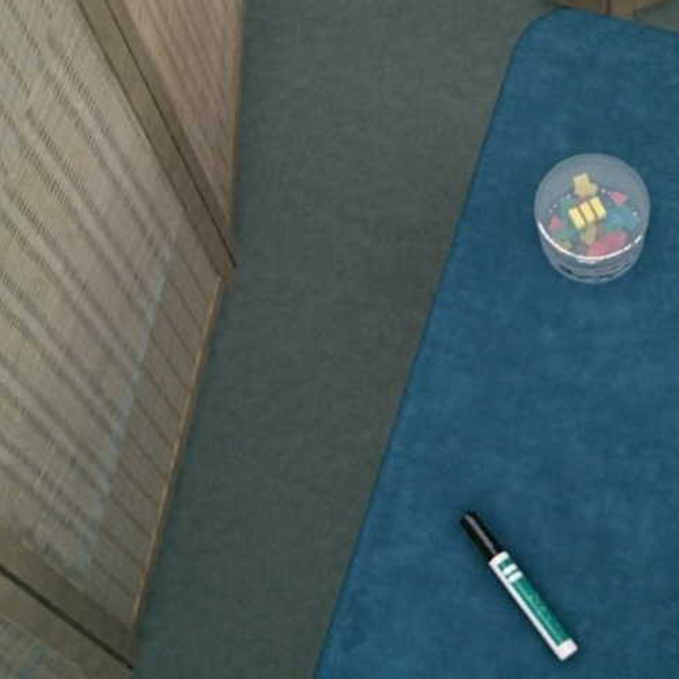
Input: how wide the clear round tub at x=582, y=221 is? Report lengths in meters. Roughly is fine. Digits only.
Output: 0.1
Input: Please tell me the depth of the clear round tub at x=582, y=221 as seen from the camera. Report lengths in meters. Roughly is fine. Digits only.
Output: 1.9
